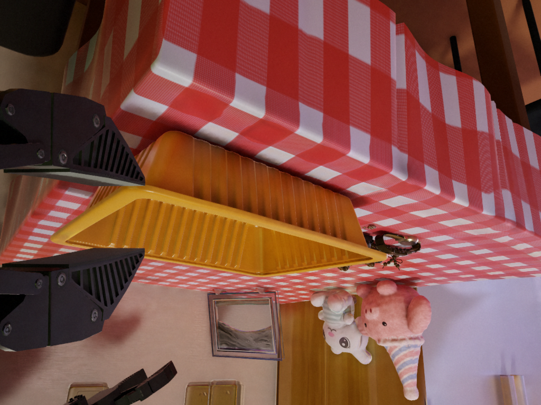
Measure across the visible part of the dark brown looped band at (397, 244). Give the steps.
Real span ~ 2.7 cm
Edges: (396, 255), (398, 234)
Span in the image = sqrt((398 - 396)**2 + (255 - 234)**2) = 21 px
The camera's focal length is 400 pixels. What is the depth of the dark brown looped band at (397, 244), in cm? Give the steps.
Distance from the camera = focal length * real span / span in the image = 400 * 2.7 / 21 = 51.4 cm
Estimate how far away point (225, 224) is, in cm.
47.9
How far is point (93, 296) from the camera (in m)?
0.154
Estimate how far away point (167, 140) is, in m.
0.277
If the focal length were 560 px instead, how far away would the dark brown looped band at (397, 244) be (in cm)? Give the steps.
Distance from the camera = focal length * real span / span in the image = 560 * 2.7 / 21 = 72.0 cm
